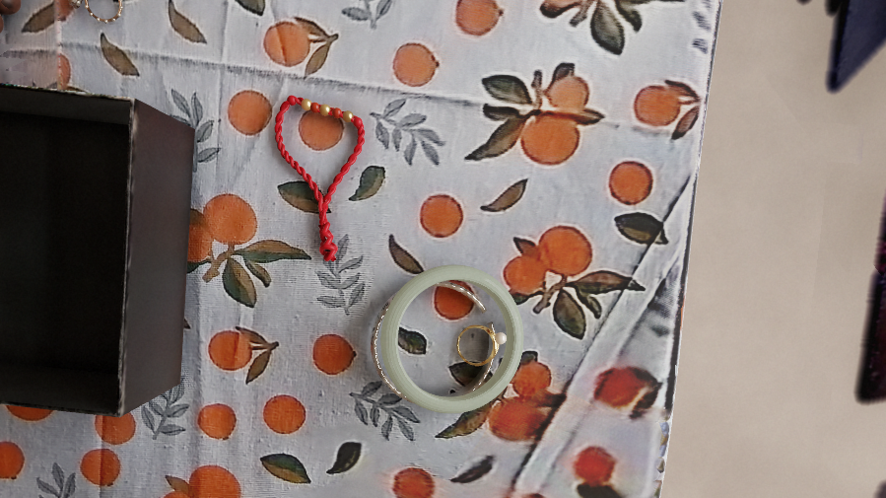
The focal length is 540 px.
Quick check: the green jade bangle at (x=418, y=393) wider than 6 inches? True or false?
False.
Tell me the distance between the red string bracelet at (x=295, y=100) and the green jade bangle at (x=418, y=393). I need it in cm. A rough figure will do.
Approx. 16 centimeters.
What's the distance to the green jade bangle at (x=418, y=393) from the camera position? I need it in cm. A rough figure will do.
Approx. 26 centimeters.
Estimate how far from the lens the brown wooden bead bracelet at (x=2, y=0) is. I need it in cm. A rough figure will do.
Approx. 25 centimeters.
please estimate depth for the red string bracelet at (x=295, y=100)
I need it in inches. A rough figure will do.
Approx. 10 inches.
